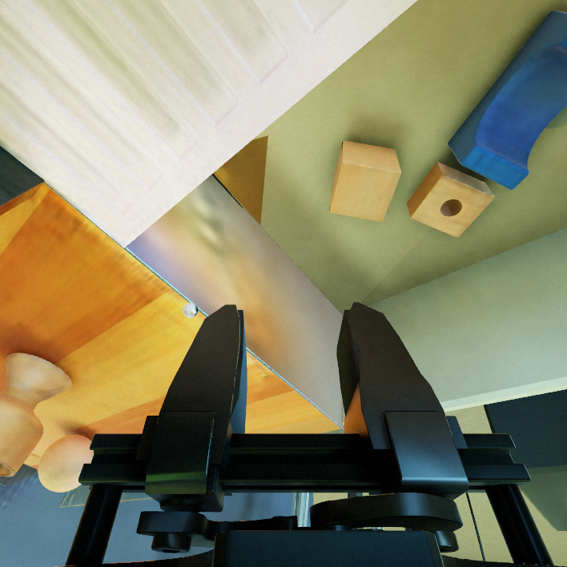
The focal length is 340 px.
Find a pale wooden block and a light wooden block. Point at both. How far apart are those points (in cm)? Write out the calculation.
Pale wooden block: pixel (452, 191), depth ≈ 17.6 cm
Light wooden block: pixel (366, 182), depth ≈ 16.7 cm
Gap across the image ≈ 4.7 cm
Depth gap = 17.6 - 16.7 = 0.9 cm
Total distance = √(gap across the image² + depth gap²) = √(4.7² + 0.9²) = 4.8 cm
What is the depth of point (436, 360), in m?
0.19
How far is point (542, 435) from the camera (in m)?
0.43
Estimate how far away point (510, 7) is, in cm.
14.0
